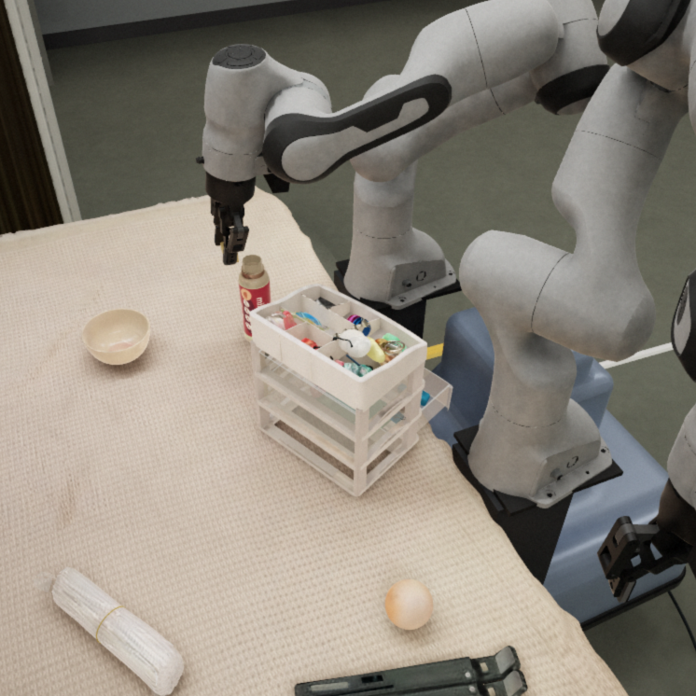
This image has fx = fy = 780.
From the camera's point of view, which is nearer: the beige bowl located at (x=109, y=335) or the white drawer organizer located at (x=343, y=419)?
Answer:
the white drawer organizer
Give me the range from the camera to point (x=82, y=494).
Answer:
46.0 inches
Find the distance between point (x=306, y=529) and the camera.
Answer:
44.4 inches
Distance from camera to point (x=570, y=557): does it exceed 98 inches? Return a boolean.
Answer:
false
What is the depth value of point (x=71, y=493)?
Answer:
46.1 inches
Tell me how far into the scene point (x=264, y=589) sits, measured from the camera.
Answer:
41.6 inches
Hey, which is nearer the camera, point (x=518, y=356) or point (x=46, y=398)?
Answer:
point (x=518, y=356)
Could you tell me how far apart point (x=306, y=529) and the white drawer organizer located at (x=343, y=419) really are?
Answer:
6.9 inches
